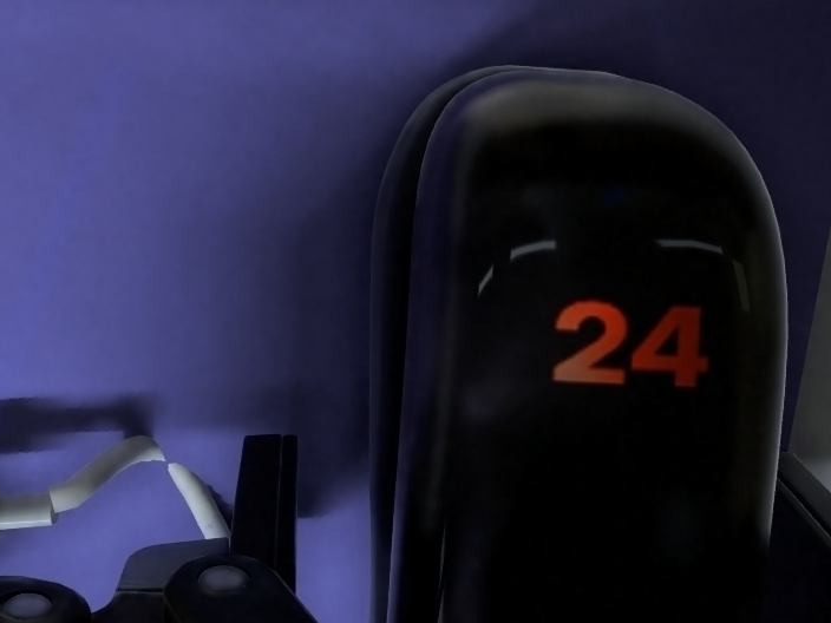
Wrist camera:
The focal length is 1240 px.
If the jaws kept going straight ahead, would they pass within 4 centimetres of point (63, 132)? no
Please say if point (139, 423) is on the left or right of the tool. left
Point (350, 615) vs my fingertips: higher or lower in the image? lower
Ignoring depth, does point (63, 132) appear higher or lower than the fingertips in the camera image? higher
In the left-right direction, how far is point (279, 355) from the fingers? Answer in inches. left 1.2 inches
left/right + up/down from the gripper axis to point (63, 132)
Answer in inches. left 2.3 inches, up 1.9 inches
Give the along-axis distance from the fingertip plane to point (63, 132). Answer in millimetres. about 6 millimetres
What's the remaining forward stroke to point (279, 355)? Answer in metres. about 0.006 metres
